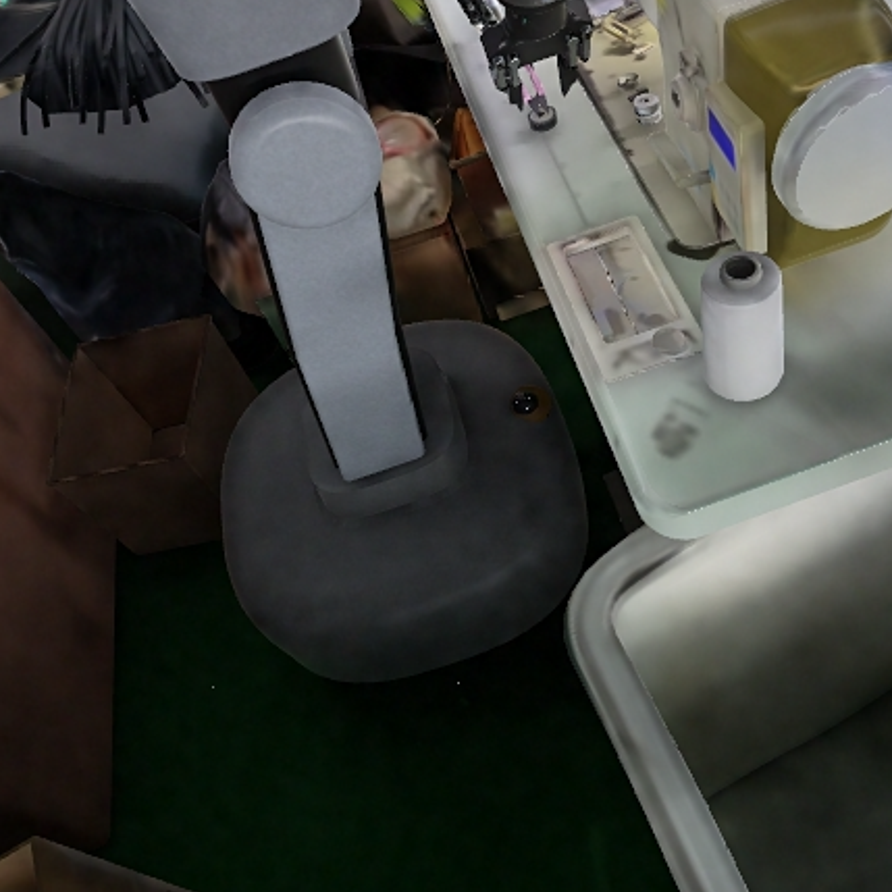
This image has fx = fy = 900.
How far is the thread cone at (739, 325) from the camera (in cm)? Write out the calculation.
Real size ≈ 5.5 cm
Opposite edges: (702, 327), (781, 324)
Apparent size = sqrt((781 - 702)^2 + (327 - 324)^2) = 79 px
Depth = focal length * real size / apparent size = 900 * 5.5 / 79 = 62.7 cm
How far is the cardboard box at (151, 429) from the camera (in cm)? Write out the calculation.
Real size ≈ 42.1 cm
Opposite edges: (123, 544), (179, 320)
Apparent size = sqrt((179 - 123)^2 + (544 - 320)^2) = 231 px
Depth = focal length * real size / apparent size = 900 * 42.1 / 231 = 164.0 cm
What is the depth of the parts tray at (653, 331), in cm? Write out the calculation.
Real size ≈ 9.1 cm
Opposite edges: (578, 318), (671, 277)
Apparent size = sqrt((671 - 578)^2 + (318 - 277)^2) = 102 px
Depth = focal length * real size / apparent size = 900 * 9.1 / 102 = 80.3 cm
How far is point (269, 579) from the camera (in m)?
1.29
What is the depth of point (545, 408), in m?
1.35
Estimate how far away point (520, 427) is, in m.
1.34
